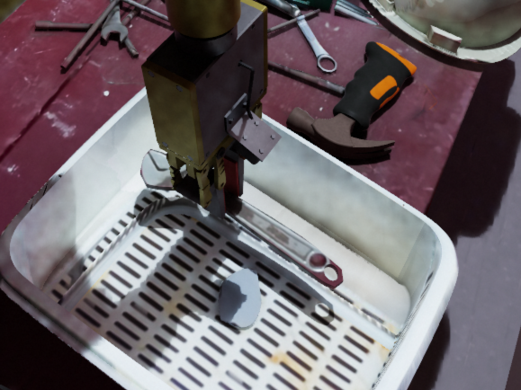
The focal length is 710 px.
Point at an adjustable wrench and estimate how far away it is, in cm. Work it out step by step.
Pixel: (283, 237)
Edge pixels: (273, 248), (289, 228)
Apparent size = √((289 − 273)² + (248 − 228)²) = 26 px
True size ≈ 2.3 cm
Depth = focal length × true size ÷ apparent size = 710 × 2.3 ÷ 26 = 62.8 cm
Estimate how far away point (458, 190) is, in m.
1.923
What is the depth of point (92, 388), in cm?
59.3
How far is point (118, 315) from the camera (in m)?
0.624
